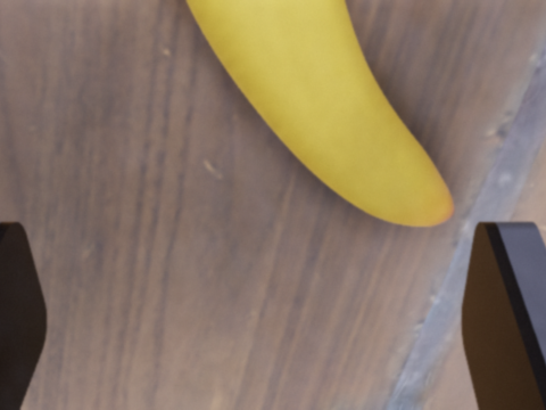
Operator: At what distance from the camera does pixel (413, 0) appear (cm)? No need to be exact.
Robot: approx. 22 cm
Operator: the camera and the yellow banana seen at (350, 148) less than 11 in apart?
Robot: yes
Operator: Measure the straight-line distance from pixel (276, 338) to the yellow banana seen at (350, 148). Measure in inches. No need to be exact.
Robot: approx. 4 in
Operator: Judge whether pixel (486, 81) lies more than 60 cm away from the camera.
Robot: no
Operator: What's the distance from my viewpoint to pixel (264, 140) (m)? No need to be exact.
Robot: approx. 0.24 m
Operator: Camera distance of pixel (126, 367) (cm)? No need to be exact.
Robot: approx. 29 cm
